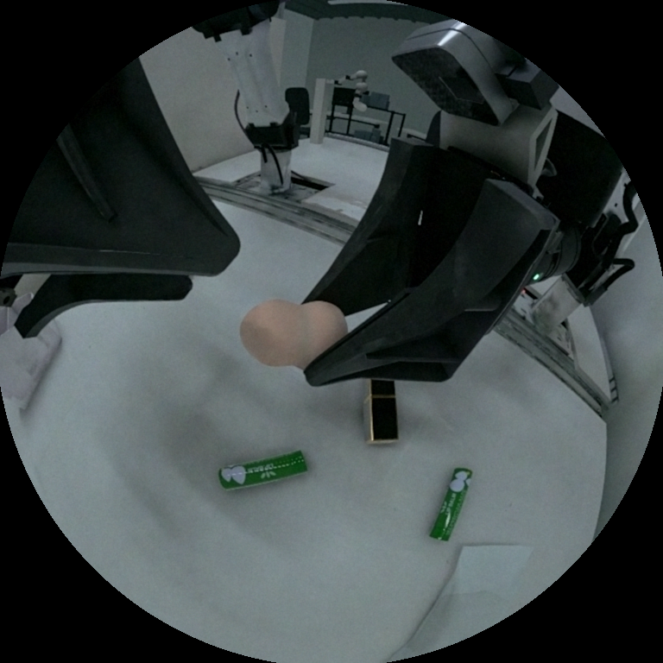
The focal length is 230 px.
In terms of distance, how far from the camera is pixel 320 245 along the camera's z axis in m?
0.31

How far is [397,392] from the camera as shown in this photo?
0.21m

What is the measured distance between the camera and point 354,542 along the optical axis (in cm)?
13.1

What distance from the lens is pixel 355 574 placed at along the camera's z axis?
0.11m

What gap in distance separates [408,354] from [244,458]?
15.3cm

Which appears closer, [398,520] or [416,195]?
[416,195]

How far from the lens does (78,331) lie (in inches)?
7.34

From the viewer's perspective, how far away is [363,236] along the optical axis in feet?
0.36

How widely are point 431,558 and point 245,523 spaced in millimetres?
165

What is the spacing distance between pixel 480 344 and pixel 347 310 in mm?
212

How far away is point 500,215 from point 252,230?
1.124ft

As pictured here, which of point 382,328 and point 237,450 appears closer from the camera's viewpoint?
point 382,328

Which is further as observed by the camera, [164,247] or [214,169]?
[214,169]

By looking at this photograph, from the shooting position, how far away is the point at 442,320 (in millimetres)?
73

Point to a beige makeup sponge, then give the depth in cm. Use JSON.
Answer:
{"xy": [292, 339], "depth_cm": 10.2}

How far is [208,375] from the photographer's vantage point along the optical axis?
0.19m

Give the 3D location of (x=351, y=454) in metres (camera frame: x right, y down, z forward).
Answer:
(0.017, 0.103, 0.174)

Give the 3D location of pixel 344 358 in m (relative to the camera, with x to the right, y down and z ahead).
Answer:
(0.005, 0.012, 0.100)
